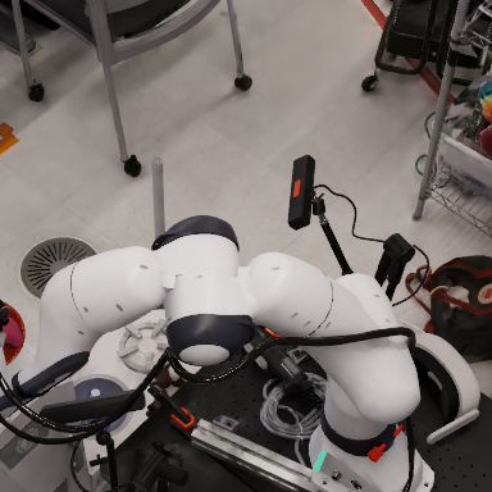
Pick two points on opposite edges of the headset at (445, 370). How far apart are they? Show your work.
Actual size ≈ 17.6 cm
Endpoints: (439, 337), (456, 429)
Apparent size = √((456 − 439)² + (429 − 337)²) = 94 px
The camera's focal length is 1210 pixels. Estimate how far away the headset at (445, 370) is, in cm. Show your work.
Distance = focal length × actual size / apparent size = 1210 × 17.6 / 94 = 226.6 cm
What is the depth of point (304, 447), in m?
2.21
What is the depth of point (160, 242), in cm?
171.8
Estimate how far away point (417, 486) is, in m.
2.08
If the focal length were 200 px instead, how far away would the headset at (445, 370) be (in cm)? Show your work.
Distance = focal length × actual size / apparent size = 200 × 17.6 / 94 = 37.4 cm
